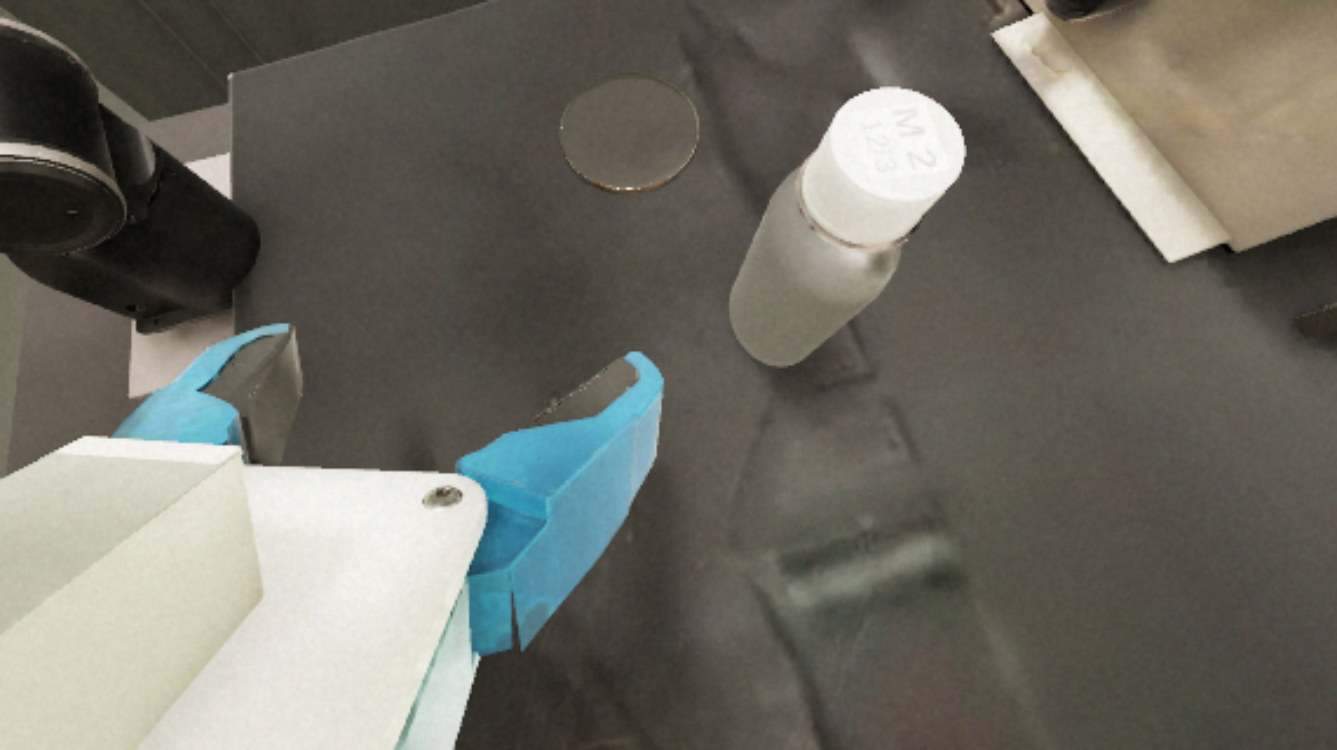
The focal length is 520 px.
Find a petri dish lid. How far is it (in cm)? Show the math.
Location: (615, 132)
Edge pixels: (561, 133), (698, 133)
Apparent size = 698 − 561 = 137 px
Physical size ≈ 9.0 cm
Depth = focal length × physical size ÷ apparent size = 520 × 9.0 ÷ 137 = 34.2 cm
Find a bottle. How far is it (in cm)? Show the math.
Location: (801, 280)
Edge pixels: (754, 236), (870, 304)
Apparent size = √((870 − 754)² + (304 − 236)²) = 134 px
Physical size ≈ 5.5 cm
Depth = focal length × physical size ÷ apparent size = 520 × 5.5 ÷ 134 = 21.3 cm
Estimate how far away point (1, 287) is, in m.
1.186
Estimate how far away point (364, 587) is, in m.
0.079
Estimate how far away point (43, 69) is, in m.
0.236
